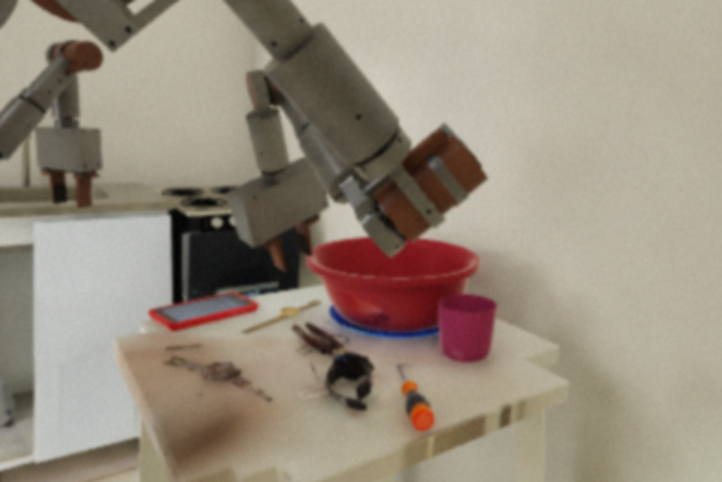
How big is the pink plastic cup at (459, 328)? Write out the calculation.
Real size ≈ 9.3 cm
Edges: (439, 328), (494, 328)
Size in pixels = 494 - 439 = 55 px
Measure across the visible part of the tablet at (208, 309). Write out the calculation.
Real size ≈ 18.6 cm
Edges: (156, 321), (253, 300)
Size in pixels = √((253 - 156)² + (321 - 300)²) = 99 px
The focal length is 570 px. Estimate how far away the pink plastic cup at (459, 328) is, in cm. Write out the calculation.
Distance from the camera = focal length · real size / size in pixels = 570 · 9.3 / 55 = 96.4 cm
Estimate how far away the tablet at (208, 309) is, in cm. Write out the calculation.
Distance from the camera = focal length · real size / size in pixels = 570 · 18.6 / 99 = 107.1 cm
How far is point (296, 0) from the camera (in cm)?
203.3
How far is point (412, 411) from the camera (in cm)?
74.7
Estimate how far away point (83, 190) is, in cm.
112.4
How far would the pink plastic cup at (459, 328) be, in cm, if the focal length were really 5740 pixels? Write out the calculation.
Distance from the camera = focal length · real size / size in pixels = 5740 · 9.3 / 55 = 970.6 cm
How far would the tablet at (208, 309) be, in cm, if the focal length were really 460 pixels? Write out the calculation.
Distance from the camera = focal length · real size / size in pixels = 460 · 18.6 / 99 = 86.4 cm
